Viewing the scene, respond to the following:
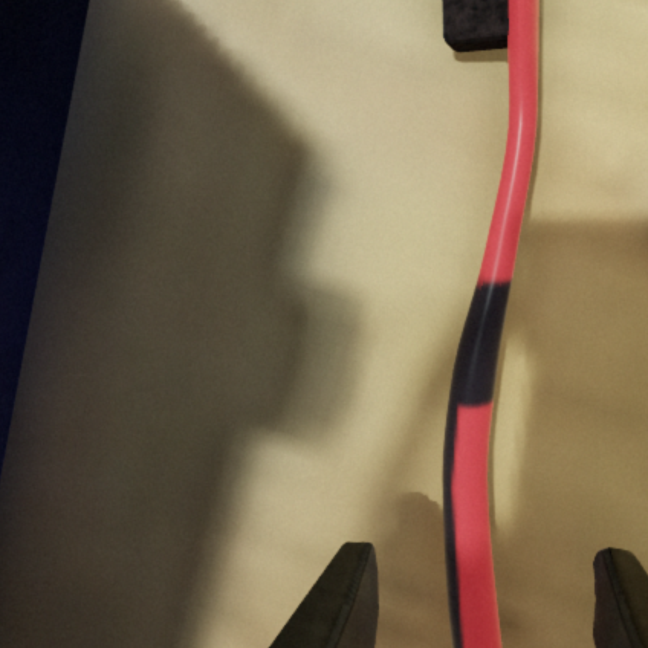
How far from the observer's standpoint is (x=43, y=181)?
0.411 feet

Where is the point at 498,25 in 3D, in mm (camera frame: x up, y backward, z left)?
(48, -92, -28)

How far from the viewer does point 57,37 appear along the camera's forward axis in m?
0.115

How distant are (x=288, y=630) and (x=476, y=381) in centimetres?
4.9

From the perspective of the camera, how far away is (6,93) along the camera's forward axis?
109 millimetres

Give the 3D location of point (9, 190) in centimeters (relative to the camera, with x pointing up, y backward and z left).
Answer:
(2.4, -11.8, 5.4)

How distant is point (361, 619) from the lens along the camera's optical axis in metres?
0.088

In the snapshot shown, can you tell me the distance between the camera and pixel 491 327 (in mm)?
103

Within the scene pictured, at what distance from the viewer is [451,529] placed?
0.114m

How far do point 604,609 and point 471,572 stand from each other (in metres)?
0.032

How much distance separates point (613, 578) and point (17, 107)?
0.121m

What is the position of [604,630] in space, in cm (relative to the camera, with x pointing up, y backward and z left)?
(-4.4, -8.4, -4.1)

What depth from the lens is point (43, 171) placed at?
124 millimetres

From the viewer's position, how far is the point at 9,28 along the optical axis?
10.5 cm

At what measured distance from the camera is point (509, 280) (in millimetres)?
103

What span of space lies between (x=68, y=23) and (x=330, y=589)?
106mm
